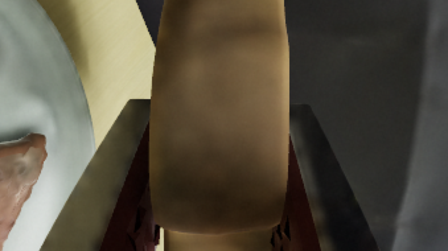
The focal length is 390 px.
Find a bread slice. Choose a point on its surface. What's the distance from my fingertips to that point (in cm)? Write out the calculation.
Where the fingertips would meet: at (217, 144), depth ≈ 7.3 cm
Bread slice: at (217, 86), depth ≈ 4.5 cm
Ahead = object depth − fingertip depth = 4.5 − 7.3 = -2.8 cm
Right of the fingertips ≈ 0.2 cm
Down from the fingertips ≈ -0.8 cm
Straight-line distance = √(ahead² + right² + down²) = √((-2.8)² + 0.2² + (-0.8)²) = 2.9 cm
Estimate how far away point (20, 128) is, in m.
0.170
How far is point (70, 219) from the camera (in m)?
0.039
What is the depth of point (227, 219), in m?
0.047
